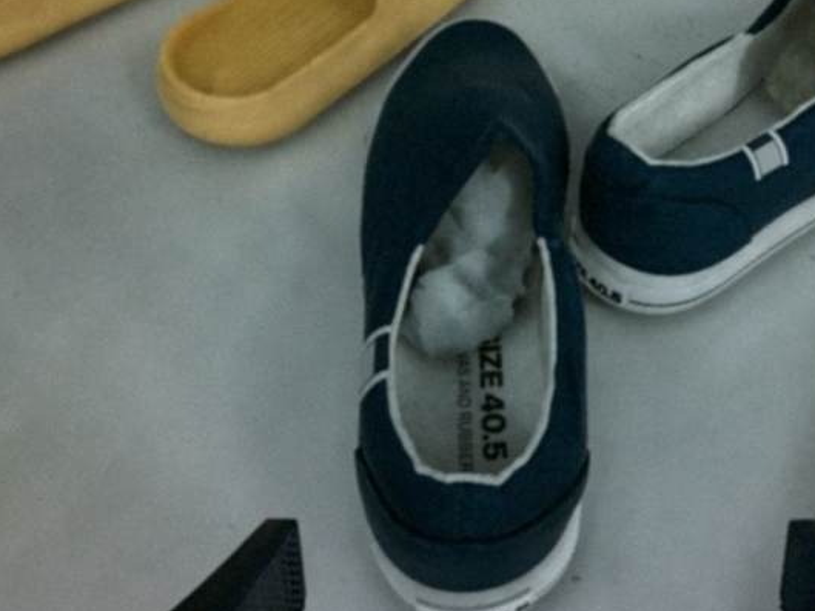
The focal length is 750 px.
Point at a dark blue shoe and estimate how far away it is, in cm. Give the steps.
Position in the image: (456, 448)
Opposite edges: (363, 322), (585, 322)
Apparent size = 585 - 363 = 222 px
Actual size ≈ 7.0 cm
Depth = focal length × actual size / apparent size = 750 × 7.0 / 222 = 23.6 cm
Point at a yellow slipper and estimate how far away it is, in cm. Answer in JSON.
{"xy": [278, 50], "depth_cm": 38.8}
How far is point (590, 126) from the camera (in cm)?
37.2
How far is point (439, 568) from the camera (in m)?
0.196
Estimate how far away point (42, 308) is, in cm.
31.4
